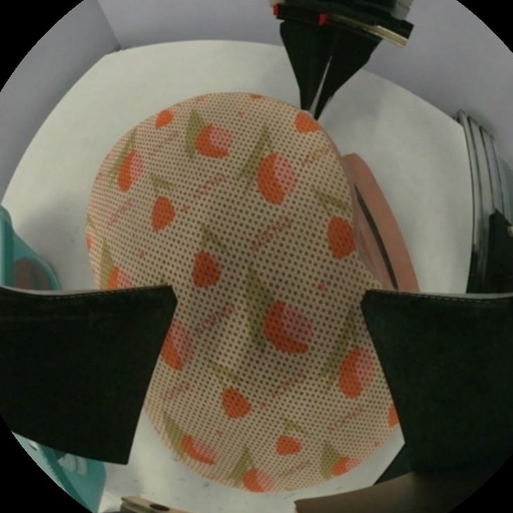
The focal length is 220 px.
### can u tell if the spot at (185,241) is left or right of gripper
Should be left.

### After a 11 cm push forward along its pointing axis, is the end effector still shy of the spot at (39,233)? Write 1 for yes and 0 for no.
0

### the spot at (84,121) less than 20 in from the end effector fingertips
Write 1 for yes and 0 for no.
1

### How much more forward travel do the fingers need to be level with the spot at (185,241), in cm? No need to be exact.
It's 3 cm.

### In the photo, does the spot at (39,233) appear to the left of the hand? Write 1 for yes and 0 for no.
1

